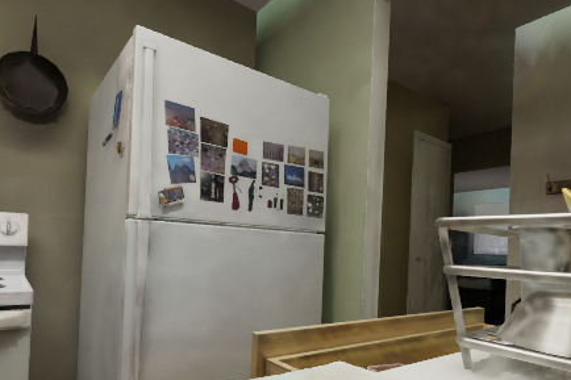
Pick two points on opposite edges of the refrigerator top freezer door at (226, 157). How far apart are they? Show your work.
Actual span ≈ 54.2 cm
Edge pixels: (221, 223), (234, 63)
Span in pixels = √((234 − 221)² + (223 − 63)²) = 161 px
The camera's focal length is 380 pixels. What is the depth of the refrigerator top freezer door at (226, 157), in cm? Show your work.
Distance from the camera = focal length × actual span / span in pixels = 380 × 54.2 / 161 = 127.9 cm
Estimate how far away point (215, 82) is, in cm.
122.4
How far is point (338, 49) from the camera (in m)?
1.69
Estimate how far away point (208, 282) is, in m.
1.22
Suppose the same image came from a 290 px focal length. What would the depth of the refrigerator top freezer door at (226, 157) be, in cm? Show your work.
Distance from the camera = focal length × actual span / span in pixels = 290 × 54.2 / 161 = 97.6 cm
